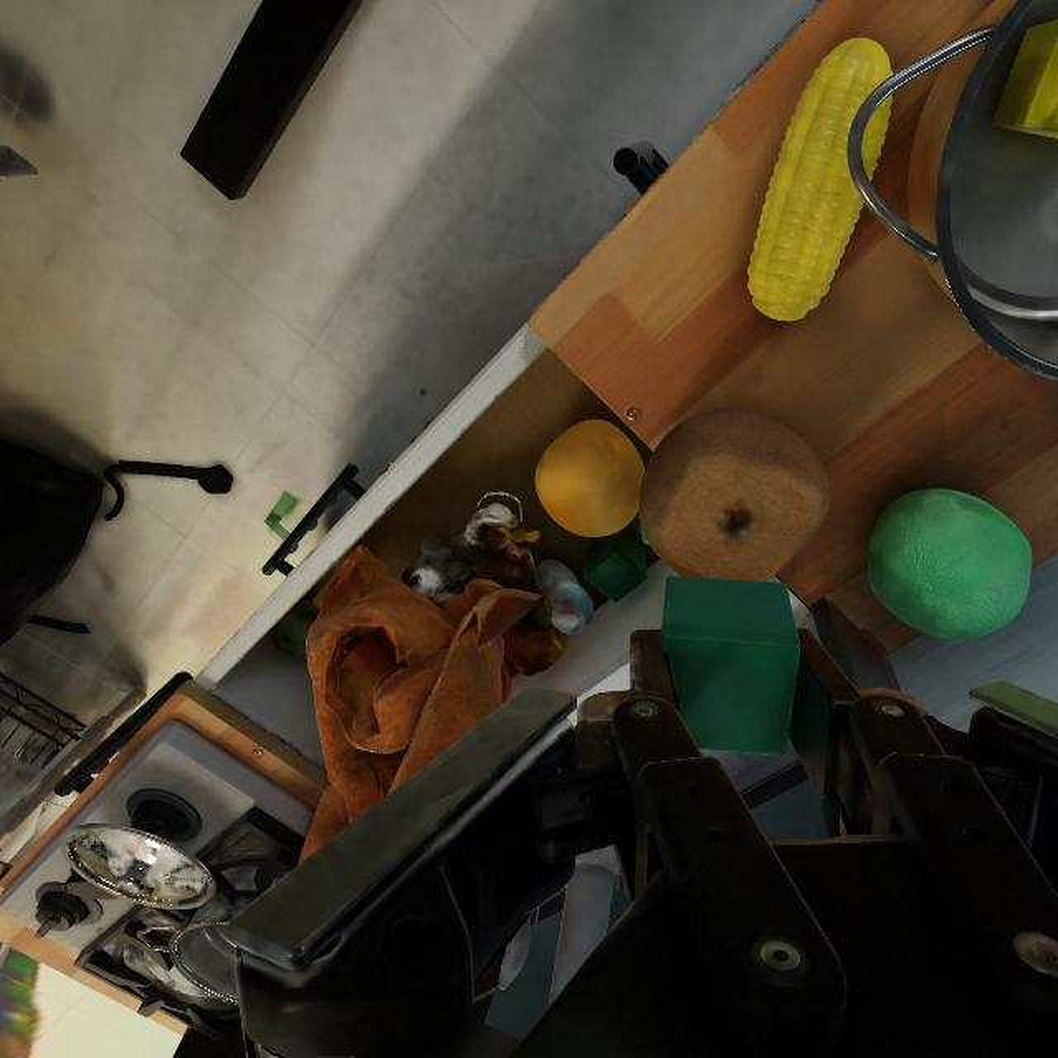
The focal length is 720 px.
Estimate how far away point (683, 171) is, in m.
0.275
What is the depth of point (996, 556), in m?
0.284
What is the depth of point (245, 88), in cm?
75.9
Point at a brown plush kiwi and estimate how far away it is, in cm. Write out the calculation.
Pixel: (766, 478)
Edges: (664, 562), (793, 433)
Size in pixels = sqrt((793 - 664)^2 + (562 - 433)^2) = 182 px
Physical size: about 7.3 cm
Depth = focal length * physical size / size in pixels = 720 * 7.3 / 182 = 28.9 cm
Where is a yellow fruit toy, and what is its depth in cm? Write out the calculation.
Pixel: (604, 478)
Edges: (553, 441), (631, 518)
Size in pixels = sqrt((631 - 553)^2 + (518 - 441)^2) = 110 px
Physical size: about 6.1 cm
Depth = focal length * physical size / size in pixels = 720 * 6.1 / 110 = 39.9 cm
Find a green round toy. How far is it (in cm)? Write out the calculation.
Pixel: (921, 569)
Edges: (926, 633), (972, 496)
Size in pixels = sqrt((972 - 926)^2 + (633 - 496)^2) = 145 px
Physical size: about 6.0 cm
Depth = focal length * physical size / size in pixels = 720 * 6.0 / 145 = 29.8 cm
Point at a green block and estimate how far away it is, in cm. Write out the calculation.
Pixel: (708, 655)
Edges: (723, 750), (733, 580)
Size in pixels = sqrt((733 - 723)^2 + (750 - 580)^2) = 170 px
Physical size: about 3.9 cm
Depth = focal length * physical size / size in pixels = 720 * 3.9 / 170 = 16.5 cm
